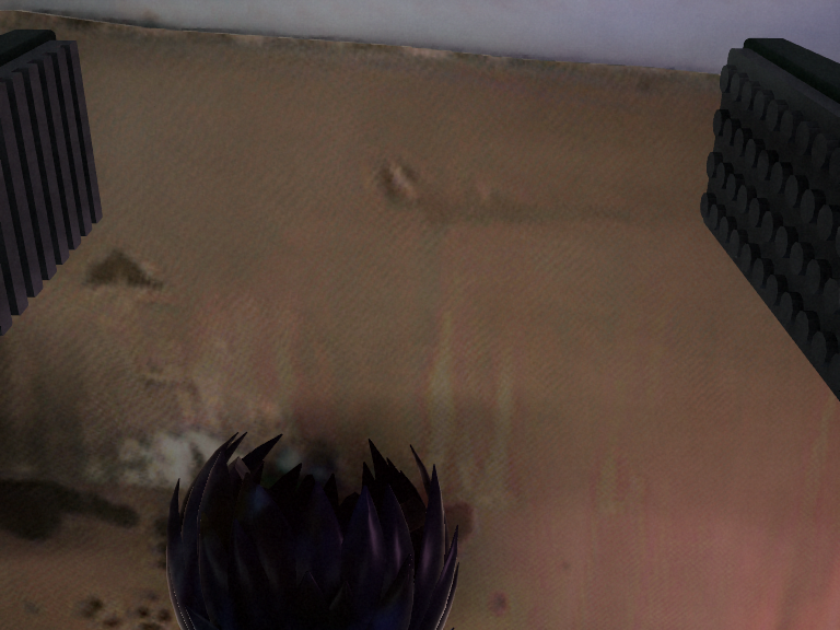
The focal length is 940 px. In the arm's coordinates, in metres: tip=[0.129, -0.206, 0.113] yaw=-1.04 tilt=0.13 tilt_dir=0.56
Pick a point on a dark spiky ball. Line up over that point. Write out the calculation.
Dark spiky ball: pixel (237, 550)
Going straight down, the gripper lands at: (407, 66)
Offset right in the image: about -0.028 m
Offset up in the image: about -0.077 m
Image right, in the arm's axes = (cos(yaw), sin(yaw)) = (cos(-1.04), sin(-1.04)) = (0.506, -0.862)
Image up, in the arm's axes = (-sin(yaw), cos(yaw)) = (0.862, 0.506)
Move = offset right * image right + offset up * image up = -0.028 * (0.506, -0.862) + (-0.077) * (0.862, 0.506) = (-0.081, -0.015) m
Goal = tip + move = (0.129, -0.206) + (-0.081, -0.015) = (0.048, -0.221) m
Distance to move = sqrt((-0.081)^2 + (-0.015)^2) = 0.082 m
Lined up already (within 0.02 m)? 0.082 >= 0.02, so no
